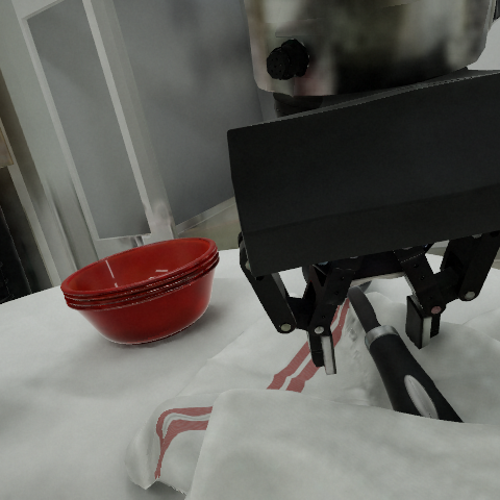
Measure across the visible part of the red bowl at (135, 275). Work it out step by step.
Physical size ≈ 15.5 cm
Opposite edges: (60, 289), (215, 245)
Apparent size = sqrt((215 - 60)^2 + (289 - 245)^2) = 161 px
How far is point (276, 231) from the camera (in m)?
0.093
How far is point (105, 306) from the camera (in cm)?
37.3
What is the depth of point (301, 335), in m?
0.360
